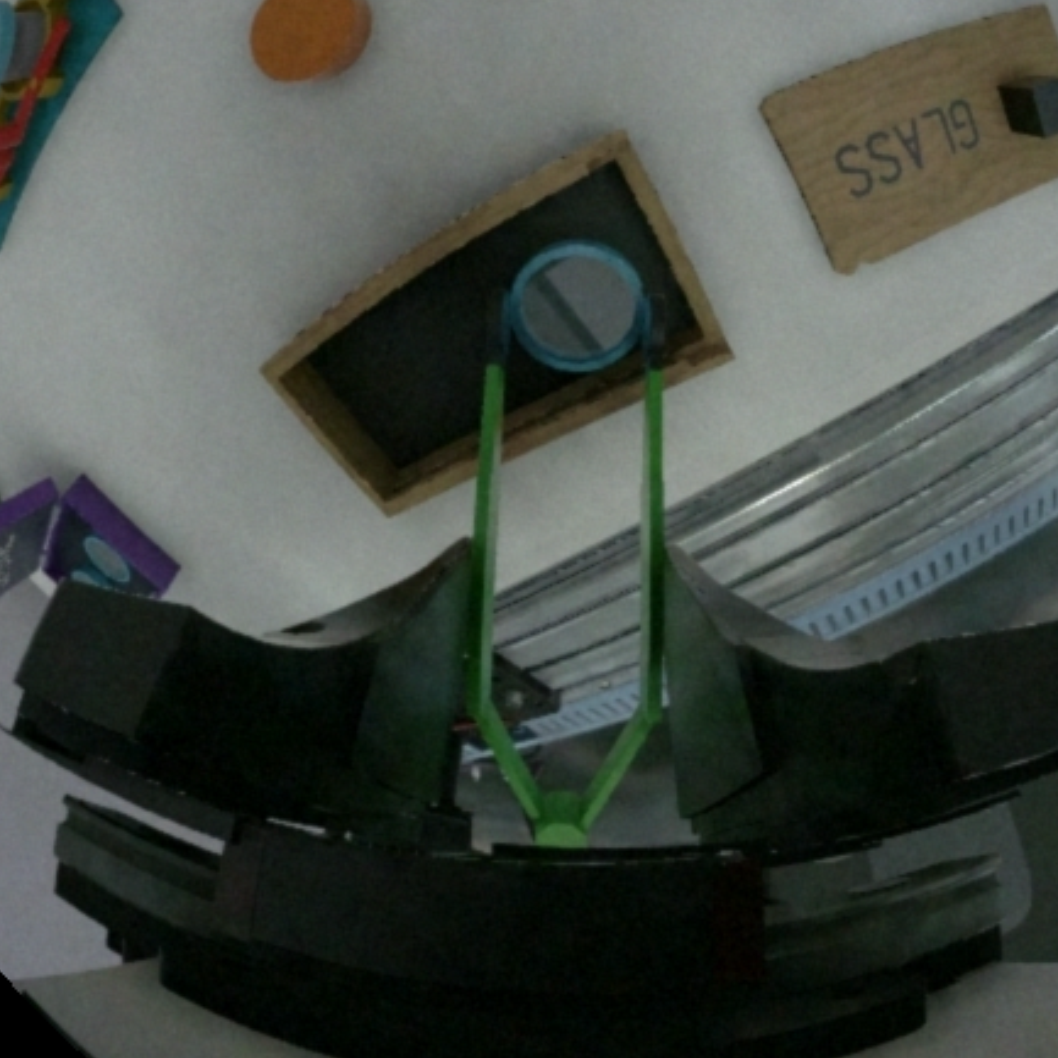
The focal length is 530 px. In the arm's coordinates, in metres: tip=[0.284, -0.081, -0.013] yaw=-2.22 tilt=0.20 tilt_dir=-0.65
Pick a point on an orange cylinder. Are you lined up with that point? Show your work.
Orange cylinder: pixel (318, 37)
Where the gripper would land: (574, 402)
Offset right in the picture ≈ -0.077 m
Offset up in the picture ≈ 0.133 m
Picture right, in the arm's axes = (cos(yaw), sin(yaw)) = (cos(-2.22), sin(-2.22)) = (-0.605, -0.797)
Picture up, in the arm's axes = (-sin(yaw), cos(yaw)) = (0.797, -0.605)
Move = offset right · picture right + offset up · picture up = -0.077 · (-0.605, -0.797) + 0.133 · (0.797, -0.605) = (0.153, -0.019) m
New position = tip + move = (0.284, -0.081) + (0.153, -0.019) = (0.437, -0.100) m
Distance to move = √(0.153² + (-0.019)²) = 0.154 m
Lined up (within 0.02 m)? 0.154 ≥ 0.02, so no
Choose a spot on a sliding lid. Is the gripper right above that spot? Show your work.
Sliding lid: pixel (939, 147)
Where the gripper would land: (574, 402)
Offset right in the picture ≈ 0.119 m
Offset up in the picture ≈ 0.111 m
Picture right, in the arm's axes = (cos(yaw), sin(yaw)) = (cos(-2.22), sin(-2.22)) = (-0.605, -0.797)
Picture up, in the arm's axes = (-sin(yaw), cos(yaw)) = (0.797, -0.605)
Move = offset right · picture right + offset up · picture up = 0.119 · (-0.605, -0.797) + 0.111 · (0.797, -0.605) = (0.016, -0.162) m
New position = tip + move = (0.284, -0.081) + (0.016, -0.162) = (0.300, -0.243) m
Distance to move = √(0.016² + (-0.162)²) = 0.163 m
Lined up (within 0.02 m)? 0.163 ≥ 0.02, so no
